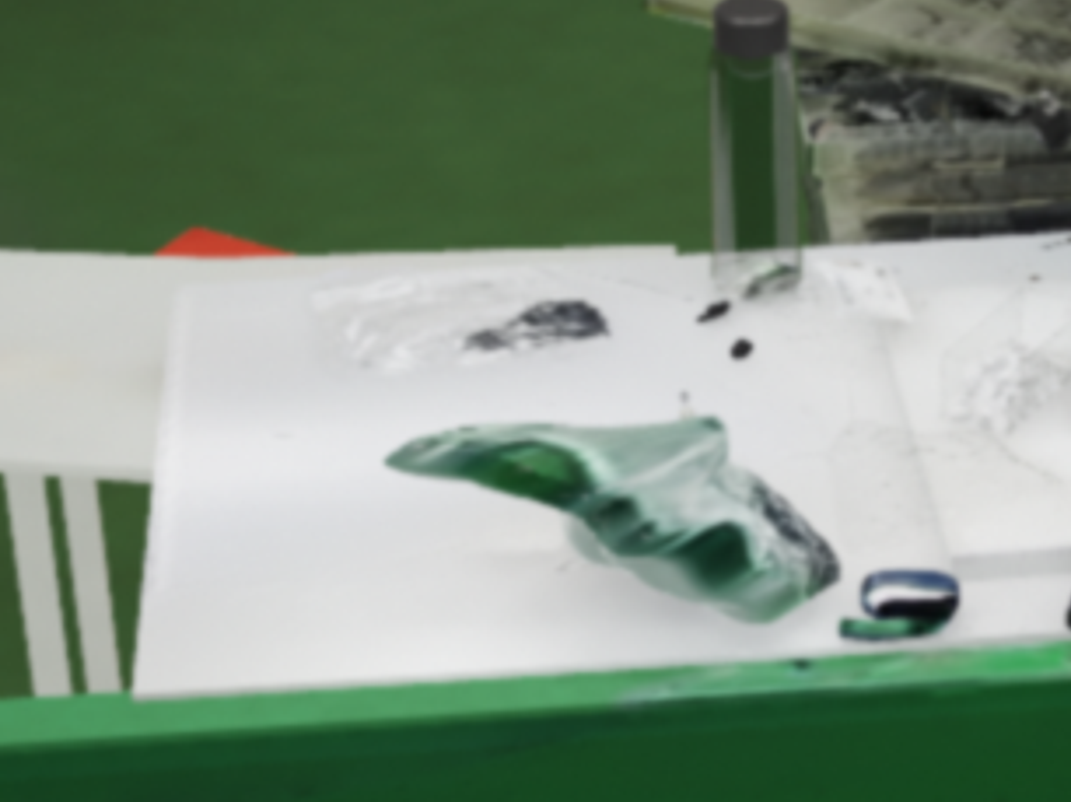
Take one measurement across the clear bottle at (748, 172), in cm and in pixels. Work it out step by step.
Actual span: about 7.1 cm
Opposite edges: (707, 174), (801, 171)
Span in the image = sqrt((801 - 707)^2 + (174 - 171)^2) = 94 px
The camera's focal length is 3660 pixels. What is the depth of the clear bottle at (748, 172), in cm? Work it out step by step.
Depth = focal length * actual span / span in the image = 3660 * 7.1 / 94 = 276.4 cm
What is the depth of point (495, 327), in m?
2.78
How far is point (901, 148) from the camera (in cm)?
292.1
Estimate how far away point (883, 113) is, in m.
2.99
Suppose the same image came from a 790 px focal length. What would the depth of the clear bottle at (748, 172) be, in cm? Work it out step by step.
Depth = focal length * actual span / span in the image = 790 * 7.1 / 94 = 59.7 cm
